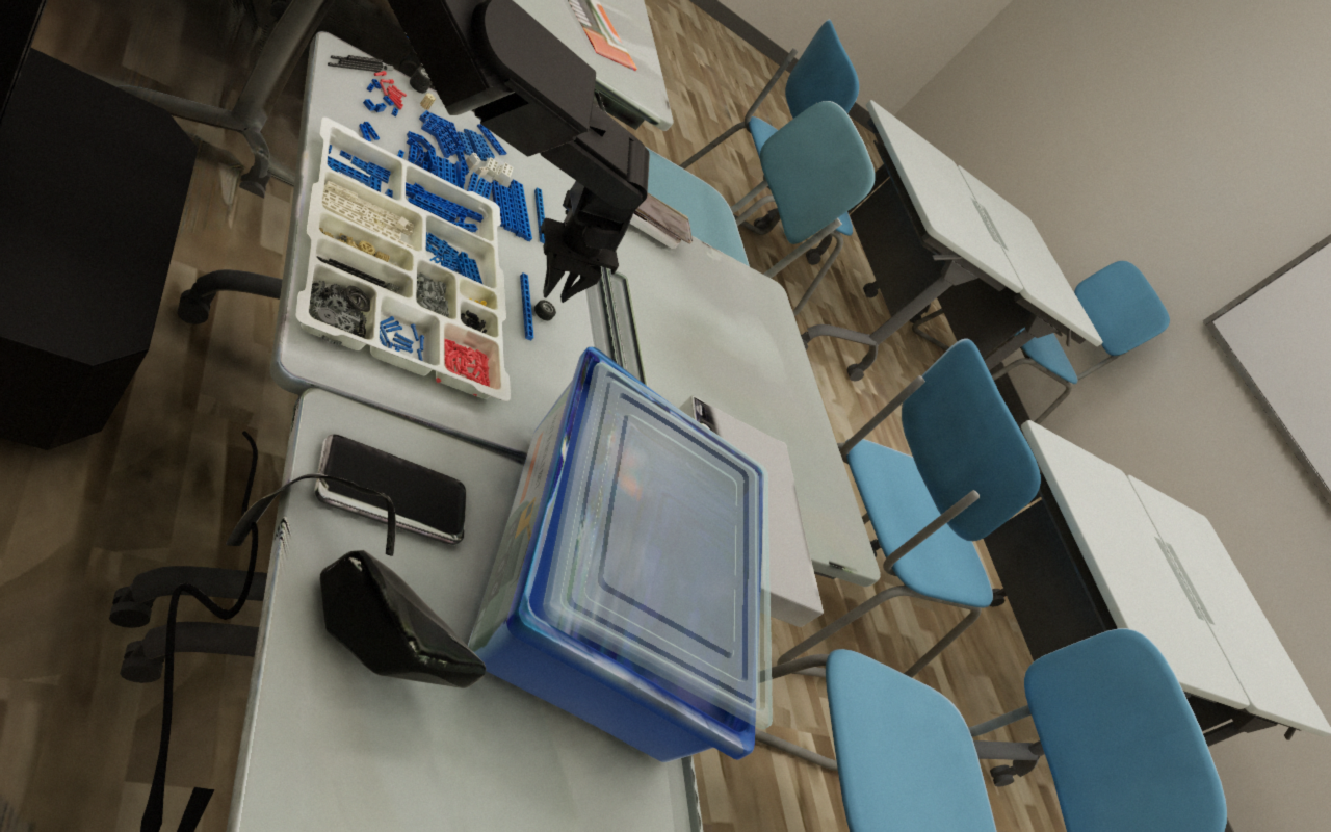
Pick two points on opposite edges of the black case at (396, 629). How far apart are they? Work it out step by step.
Real span ≈ 7.6 cm
Endpoints: (362, 664), (424, 602)
Span in the image = sqrt((424 - 362)^2 + (664 - 602)^2) = 88 px
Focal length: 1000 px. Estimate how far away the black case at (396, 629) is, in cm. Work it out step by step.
Distance from the camera = focal length * real span / span in the image = 1000 * 7.6 / 88 = 86.4 cm
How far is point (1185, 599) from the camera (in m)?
2.51
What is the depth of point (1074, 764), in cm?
177.3
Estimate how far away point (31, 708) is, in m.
1.30
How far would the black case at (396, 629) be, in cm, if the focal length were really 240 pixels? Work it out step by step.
Distance from the camera = focal length * real span / span in the image = 240 * 7.6 / 88 = 20.7 cm
